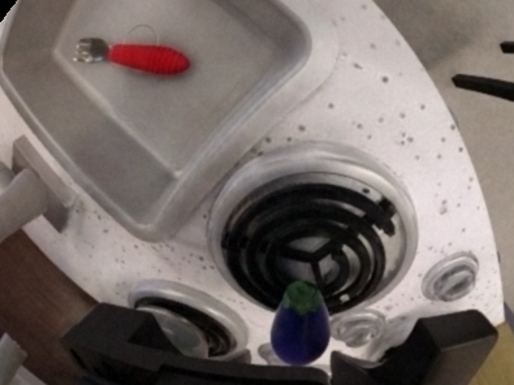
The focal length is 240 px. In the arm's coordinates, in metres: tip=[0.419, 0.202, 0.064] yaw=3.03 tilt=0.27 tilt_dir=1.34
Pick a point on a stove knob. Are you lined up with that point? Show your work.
Stove knob: at (353, 331)
Spot straight below the gripper: (292, 319)
Gap right in the image ≈ 0.051 m
Gap up in the image ≈ -0.035 m
Image right, in the arm's axes = (cos(yaw), sin(yaw)) = (cos(3.03), sin(3.03)) = (-0.994, 0.111)
Image up, in the arm's axes = (-sin(yaw), cos(yaw)) = (-0.111, -0.994)
Move = gap right * image right + gap up * image up = 0.051 * (-0.994, 0.111) + (-0.035) * (-0.111, -0.994) = (-0.047, 0.040) m
New position = tip + move = (0.419, 0.202) + (-0.047, 0.040) = (0.372, 0.242) m
Distance to move = sqrt((-0.047)^2 + 0.040^2) = 0.062 m
Lined up (within 0.02 m)? 0.062 >= 0.02, so no
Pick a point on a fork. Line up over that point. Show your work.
Fork: at (139, 61)
Spot straight below the gripper: (292, 319)
Gap right in the image ≈ -0.118 m
Gap up in the image ≈ 0.181 m
Image right, in the arm's axes = (cos(yaw), sin(yaw)) = (cos(3.03), sin(3.03)) = (-0.994, 0.111)
Image up, in the arm's axes = (-sin(yaw), cos(yaw)) = (-0.111, -0.994)
Move = gap right * image right + gap up * image up = -0.118 * (-0.994, 0.111) + 0.181 * (-0.111, -0.994) = (0.097, -0.193) m
New position = tip + move = (0.419, 0.202) + (0.097, -0.193) = (0.516, 0.009) m
Distance to move = sqrt(0.097^2 + (-0.193)^2) = 0.216 m
Lined up to begin with (within 0.02 m)? 0.216 >= 0.02, so no
